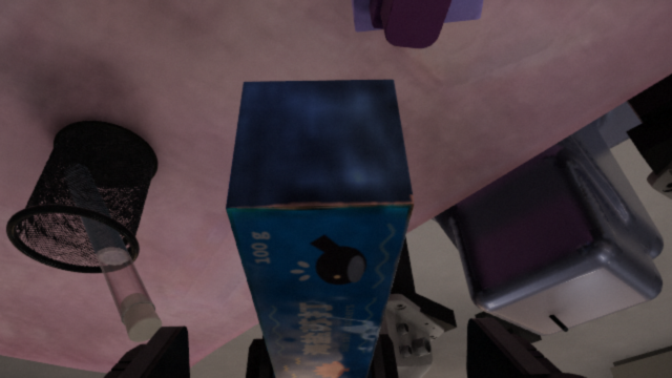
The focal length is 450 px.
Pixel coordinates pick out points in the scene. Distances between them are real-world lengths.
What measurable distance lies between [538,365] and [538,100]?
1.059 ft

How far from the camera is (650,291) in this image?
0.621m

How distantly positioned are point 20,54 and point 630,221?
2.362ft

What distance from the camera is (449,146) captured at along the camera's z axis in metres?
0.420

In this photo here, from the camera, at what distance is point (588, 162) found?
62.9cm

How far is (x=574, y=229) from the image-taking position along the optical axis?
1.870 ft

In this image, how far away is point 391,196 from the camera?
0.121 metres

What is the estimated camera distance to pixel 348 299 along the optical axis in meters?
0.162

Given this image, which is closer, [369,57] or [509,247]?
[369,57]

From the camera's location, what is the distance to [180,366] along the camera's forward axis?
0.420ft

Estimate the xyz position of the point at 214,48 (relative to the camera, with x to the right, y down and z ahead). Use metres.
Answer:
(-0.088, -0.102, 0.329)

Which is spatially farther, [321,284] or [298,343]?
[298,343]

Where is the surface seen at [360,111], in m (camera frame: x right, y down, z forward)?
(0.008, -0.024, 0.142)

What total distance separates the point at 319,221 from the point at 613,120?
0.962 m

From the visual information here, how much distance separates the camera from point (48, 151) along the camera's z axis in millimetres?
400

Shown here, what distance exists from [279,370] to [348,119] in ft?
0.458

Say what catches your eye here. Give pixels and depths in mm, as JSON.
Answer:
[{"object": "blue box", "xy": [329, 137], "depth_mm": 135}, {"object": "black pen holder", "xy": [90, 144], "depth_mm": 360}, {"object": "long cylinder", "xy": [112, 247], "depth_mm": 319}]

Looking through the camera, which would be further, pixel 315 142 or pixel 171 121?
pixel 171 121
